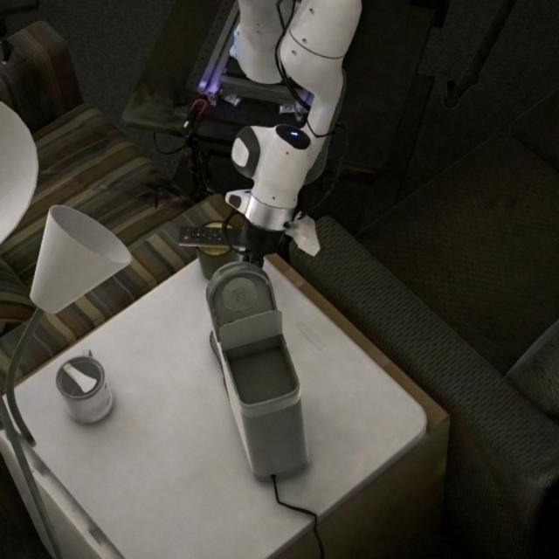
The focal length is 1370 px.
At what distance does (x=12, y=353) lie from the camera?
108.96 inches

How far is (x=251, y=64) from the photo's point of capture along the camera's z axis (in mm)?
2899

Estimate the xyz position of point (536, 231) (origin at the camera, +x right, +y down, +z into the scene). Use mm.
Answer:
(577, -107, 3077)

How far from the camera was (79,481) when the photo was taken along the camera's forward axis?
100.20 inches

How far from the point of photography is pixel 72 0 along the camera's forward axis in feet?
13.886

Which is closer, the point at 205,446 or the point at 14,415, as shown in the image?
the point at 14,415

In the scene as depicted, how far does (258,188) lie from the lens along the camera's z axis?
248.9 cm

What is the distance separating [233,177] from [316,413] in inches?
52.47

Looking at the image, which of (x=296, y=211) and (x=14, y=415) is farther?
(x=296, y=211)

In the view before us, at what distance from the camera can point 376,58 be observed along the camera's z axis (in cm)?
302.4

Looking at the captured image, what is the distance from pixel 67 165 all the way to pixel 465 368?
115.2 cm

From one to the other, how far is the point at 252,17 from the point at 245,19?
2.7 centimetres

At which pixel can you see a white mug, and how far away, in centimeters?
(84,409), 256.3 centimeters

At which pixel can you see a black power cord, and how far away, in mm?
(315, 516), 2463 mm

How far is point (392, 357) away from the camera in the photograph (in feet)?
9.076

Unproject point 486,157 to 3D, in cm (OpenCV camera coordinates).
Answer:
(48.7, -28.6, 321.7)

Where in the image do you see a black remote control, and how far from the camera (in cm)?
(187, 235), 270.2 cm

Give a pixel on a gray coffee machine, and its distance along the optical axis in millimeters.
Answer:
(251, 310), 2340 millimeters

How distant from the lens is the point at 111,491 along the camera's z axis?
253.0 centimetres

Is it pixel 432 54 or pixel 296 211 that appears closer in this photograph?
pixel 296 211

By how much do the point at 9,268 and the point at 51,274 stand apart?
140.0 centimetres
